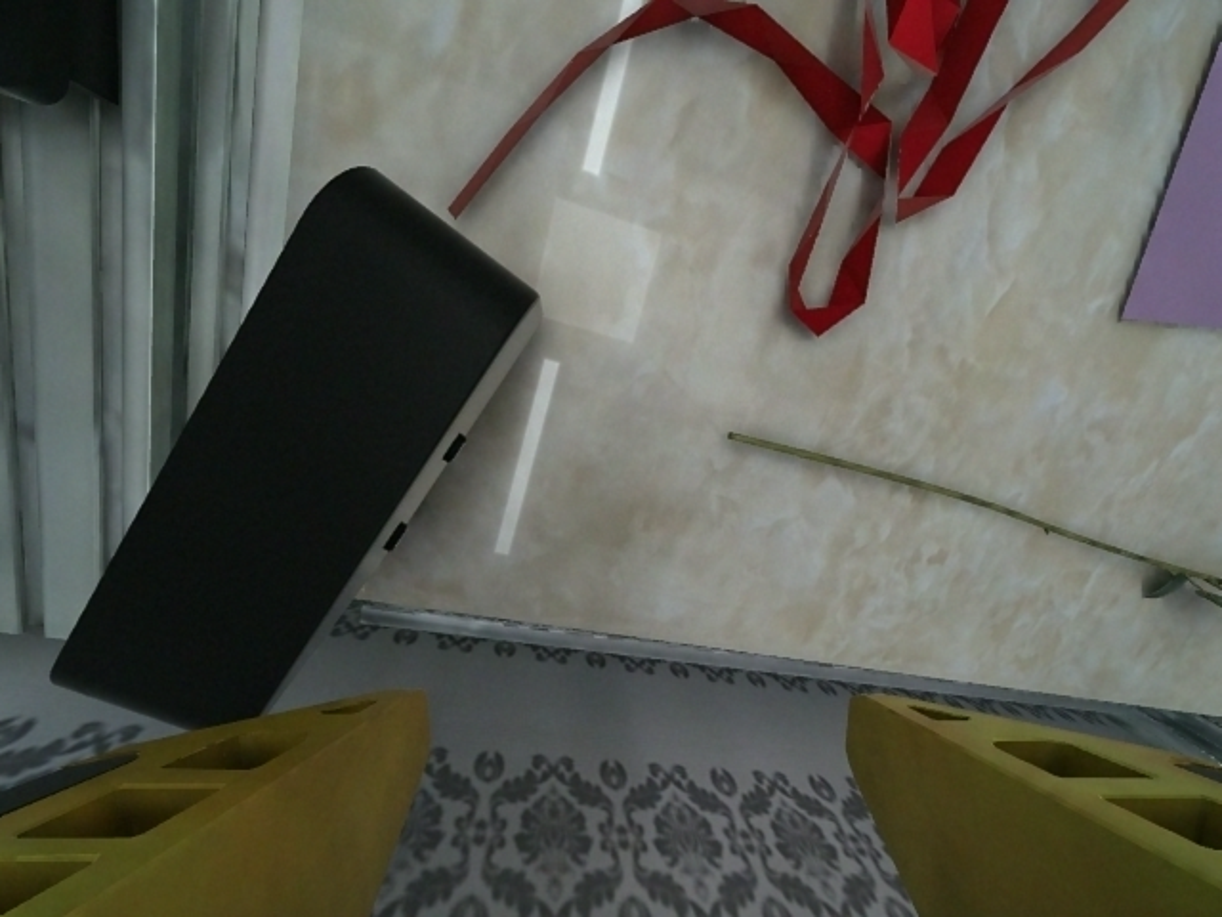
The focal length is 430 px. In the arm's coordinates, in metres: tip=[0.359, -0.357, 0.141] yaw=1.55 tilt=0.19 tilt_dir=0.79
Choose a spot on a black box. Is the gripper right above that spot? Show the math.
Black box: pixel (302, 480)
Spot straight below the gripper: (580, 477)
Gap right in the image: about -0.065 m
Gap up in the image: about 0.038 m
Image right, in the arm's axes = (cos(yaw), sin(yaw)) = (cos(1.55), sin(1.55)) = (0.021, 1.000)
Image up, in the arm's axes = (-sin(yaw), cos(yaw)) = (-1.000, 0.021)
Move = gap right * image right + gap up * image up = -0.065 * (0.021, 1.000) + 0.038 * (-1.000, 0.021) = (-0.039, -0.064) m
Target = tip + move = (0.359, -0.357) + (-0.039, -0.064) = (0.320, -0.421) m
Length of the move = sqrt((-0.039)^2 + (-0.064)^2) = 0.075 m
Lined up (within 0.02 m)? 0.075 >= 0.02, so no
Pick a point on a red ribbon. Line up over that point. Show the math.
Red ribbon: pixel (844, 113)
Spot straight below the gripper: (580, 477)
Gap right in the image: about 0.113 m
Gap up in the image: about 0.155 m
Image right, in the arm's axes = (cos(yaw), sin(yaw)) = (cos(1.55), sin(1.55)) = (0.021, 1.000)
Image up, in the arm's axes = (-sin(yaw), cos(yaw)) = (-1.000, 0.021)
Move = gap right * image right + gap up * image up = 0.113 * (0.021, 1.000) + 0.155 * (-1.000, 0.021) = (-0.153, 0.116) m
Target = tip + move = (0.359, -0.357) + (-0.153, 0.116) = (0.206, -0.241) m
Length of the move = sqrt((-0.153)^2 + 0.116^2) = 0.192 m
Lined up before the move (within 0.02 m)? 0.192 >= 0.02, so no
